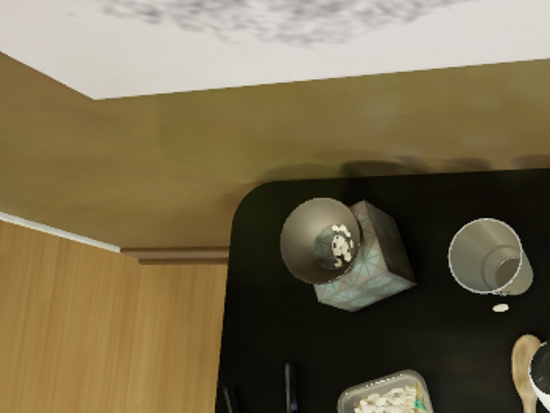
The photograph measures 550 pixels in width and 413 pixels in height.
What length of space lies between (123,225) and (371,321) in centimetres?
83.9

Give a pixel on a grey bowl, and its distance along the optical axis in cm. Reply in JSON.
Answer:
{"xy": [296, 234], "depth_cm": 131.9}

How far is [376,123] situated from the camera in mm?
1189

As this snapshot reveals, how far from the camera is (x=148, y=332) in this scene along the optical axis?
7.941 feet

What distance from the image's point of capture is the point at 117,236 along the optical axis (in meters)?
2.22

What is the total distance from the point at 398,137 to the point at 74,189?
2.423 ft

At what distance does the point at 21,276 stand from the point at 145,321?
0.45 m

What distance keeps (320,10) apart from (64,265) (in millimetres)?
1959

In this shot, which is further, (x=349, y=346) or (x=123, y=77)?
(x=349, y=346)

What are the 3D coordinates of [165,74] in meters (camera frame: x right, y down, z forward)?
(-0.112, -0.137, 0.955)

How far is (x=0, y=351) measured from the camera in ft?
8.62

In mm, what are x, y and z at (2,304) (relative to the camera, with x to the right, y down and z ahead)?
(-760, 274, 2665)

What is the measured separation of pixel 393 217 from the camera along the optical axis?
141.8cm

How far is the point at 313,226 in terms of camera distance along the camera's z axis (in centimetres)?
132.5

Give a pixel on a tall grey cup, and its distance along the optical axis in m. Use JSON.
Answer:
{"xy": [502, 259], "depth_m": 1.315}

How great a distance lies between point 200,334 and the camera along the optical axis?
234.9 centimetres

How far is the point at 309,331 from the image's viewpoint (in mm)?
1442
